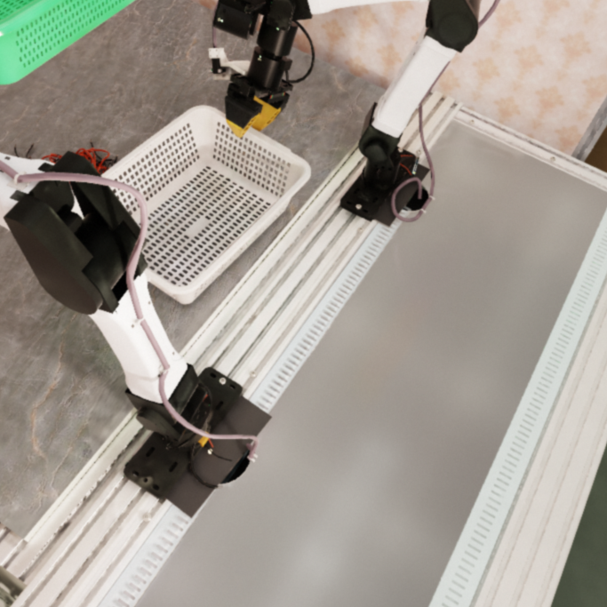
How far is the white plastic basket at pixel (203, 133) from where the picture was taken?

116.2 cm

Depth-wise, which is further back, the spot at pixel (59, 264) or the spot at pixel (184, 336)?

the spot at pixel (184, 336)

which is nearer, the spot at pixel (535, 141) or the spot at pixel (58, 601)

the spot at pixel (58, 601)

Checking: how far is the spot at pixel (190, 95) from my camera right now?

130.5 cm

How far is the spot at pixel (272, 326) from me, looking through this camera?

102.3 cm

In this photo, does the spot at pixel (396, 151) lie less than 65 cm from the point the shot was taken from? Reply YES or NO.

NO

Quick check: how far is the spot at pixel (184, 336) from the white plastic basket at pixel (203, 133)?

40.2 cm

